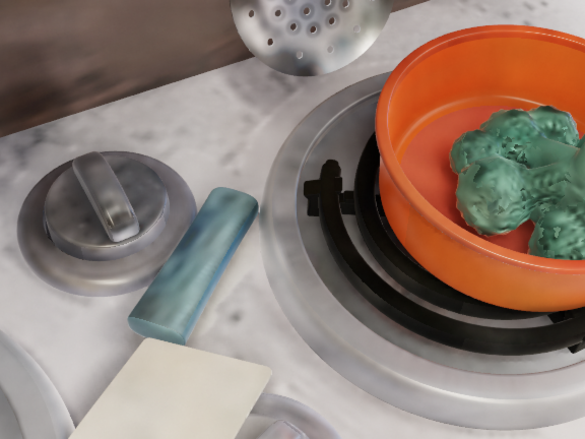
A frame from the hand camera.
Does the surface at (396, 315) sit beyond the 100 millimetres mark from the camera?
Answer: yes
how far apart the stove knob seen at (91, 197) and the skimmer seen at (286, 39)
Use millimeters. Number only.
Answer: 75
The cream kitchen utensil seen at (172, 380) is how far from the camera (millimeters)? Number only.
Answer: 210
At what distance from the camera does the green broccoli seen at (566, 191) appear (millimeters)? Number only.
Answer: 211
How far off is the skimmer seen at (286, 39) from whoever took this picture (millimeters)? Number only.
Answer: 210
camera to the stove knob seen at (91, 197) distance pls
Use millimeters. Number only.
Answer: 237
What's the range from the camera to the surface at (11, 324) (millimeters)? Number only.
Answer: 232
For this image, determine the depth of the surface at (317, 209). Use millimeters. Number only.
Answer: 249
